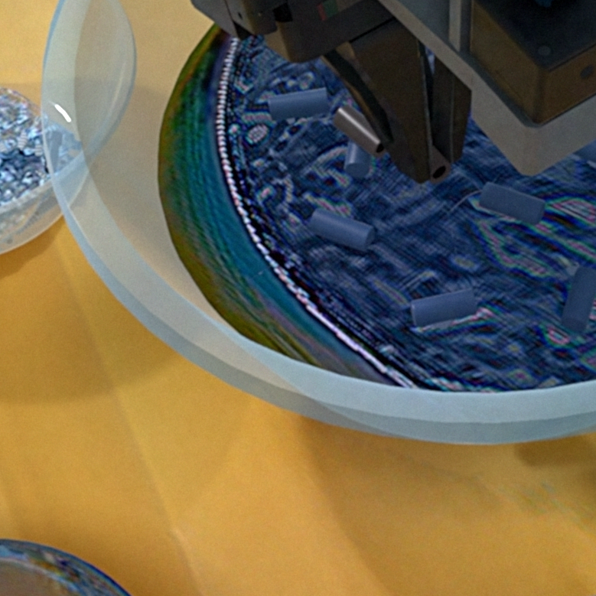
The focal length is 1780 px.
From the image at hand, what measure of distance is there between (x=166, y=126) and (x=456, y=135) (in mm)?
126

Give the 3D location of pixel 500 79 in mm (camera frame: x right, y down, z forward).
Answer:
(50, -54, 438)

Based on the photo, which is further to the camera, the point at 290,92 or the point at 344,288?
the point at 290,92

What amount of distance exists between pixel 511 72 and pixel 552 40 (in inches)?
0.63

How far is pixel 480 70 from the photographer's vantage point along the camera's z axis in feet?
1.460

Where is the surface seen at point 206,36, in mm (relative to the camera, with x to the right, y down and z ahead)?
(-33, -96, 649)

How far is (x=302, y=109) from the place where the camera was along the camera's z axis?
1.989 ft

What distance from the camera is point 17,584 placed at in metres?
0.542

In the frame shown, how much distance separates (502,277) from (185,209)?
4.39 inches

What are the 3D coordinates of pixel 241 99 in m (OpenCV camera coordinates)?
(-0.020, -0.070, 0.624)

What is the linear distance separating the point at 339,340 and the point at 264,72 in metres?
0.114

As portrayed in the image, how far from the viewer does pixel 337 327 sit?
571 mm

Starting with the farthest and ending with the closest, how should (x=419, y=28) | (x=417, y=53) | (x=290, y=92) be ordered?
(x=290, y=92) → (x=417, y=53) → (x=419, y=28)

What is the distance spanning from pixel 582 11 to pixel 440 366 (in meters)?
0.169

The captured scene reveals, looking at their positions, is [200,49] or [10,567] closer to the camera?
[10,567]

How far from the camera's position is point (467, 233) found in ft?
1.889

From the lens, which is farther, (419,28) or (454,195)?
(454,195)

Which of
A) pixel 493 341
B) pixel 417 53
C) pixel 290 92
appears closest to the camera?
pixel 417 53

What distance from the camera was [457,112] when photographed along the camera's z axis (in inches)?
21.15

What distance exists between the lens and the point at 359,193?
587 mm

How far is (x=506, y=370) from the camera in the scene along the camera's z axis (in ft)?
1.850

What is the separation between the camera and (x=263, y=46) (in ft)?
2.101
